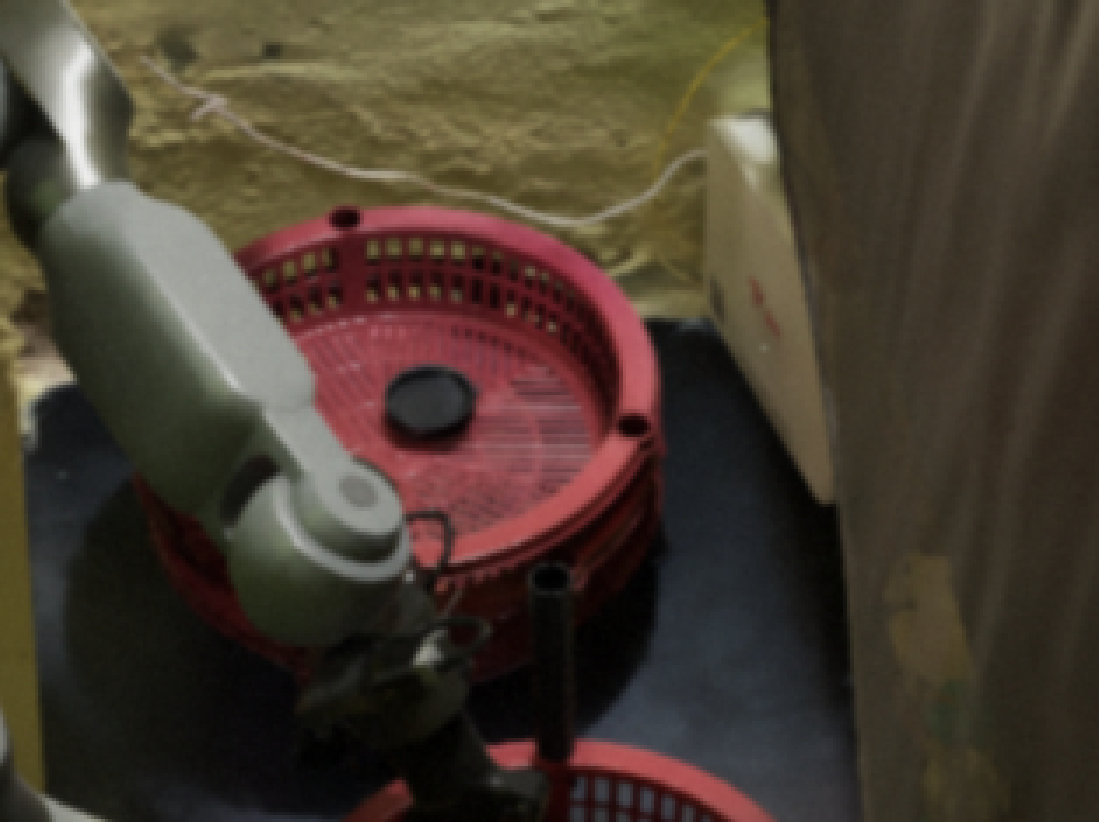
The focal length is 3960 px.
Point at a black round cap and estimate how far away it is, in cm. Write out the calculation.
Pixel: (421, 411)
Opposite edges: (385, 402), (475, 402)
Span in pixels = 475 - 385 = 90 px
Real span ~ 5.4 cm
Distance from the camera = focal length * real span / span in pixels = 3960 * 5.4 / 90 = 237.6 cm
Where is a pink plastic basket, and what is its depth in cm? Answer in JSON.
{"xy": [463, 334], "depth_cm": 244.7}
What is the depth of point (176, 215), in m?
2.186
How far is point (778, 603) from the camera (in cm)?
242.5
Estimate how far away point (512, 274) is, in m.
2.445
